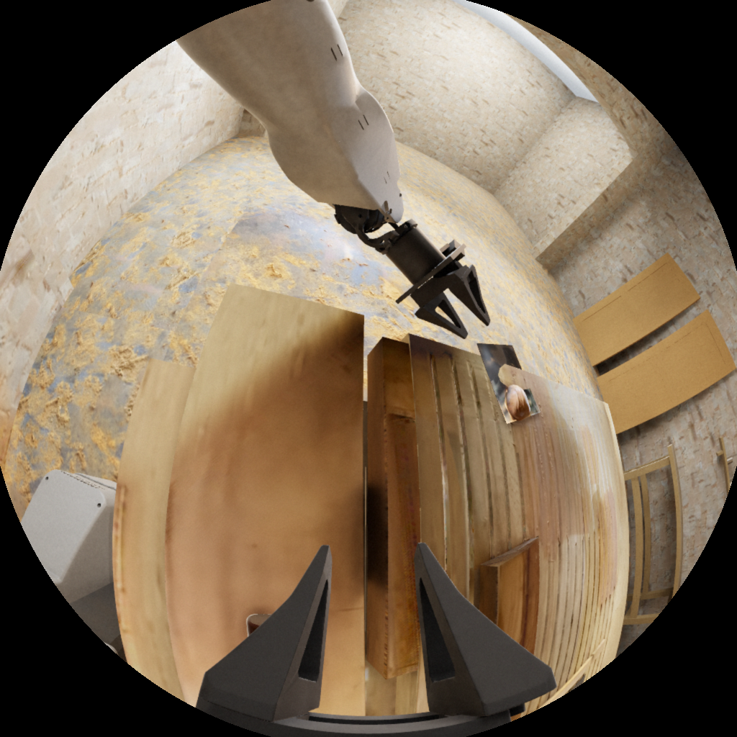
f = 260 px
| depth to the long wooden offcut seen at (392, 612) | 14.0 centimetres. |
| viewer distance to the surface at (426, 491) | 20.8 centimetres. |
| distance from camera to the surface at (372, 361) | 27.5 centimetres. |
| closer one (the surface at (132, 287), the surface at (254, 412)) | The surface at (254, 412). |
